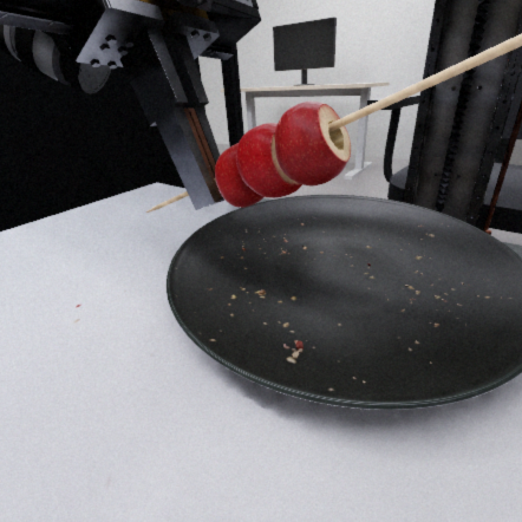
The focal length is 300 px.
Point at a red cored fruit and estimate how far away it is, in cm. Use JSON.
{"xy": [310, 132], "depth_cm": 10.1}
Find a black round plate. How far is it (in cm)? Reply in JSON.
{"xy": [387, 304], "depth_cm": 16.5}
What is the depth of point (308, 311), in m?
0.161
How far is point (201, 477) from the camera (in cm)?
10.3
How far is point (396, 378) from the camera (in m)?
0.113
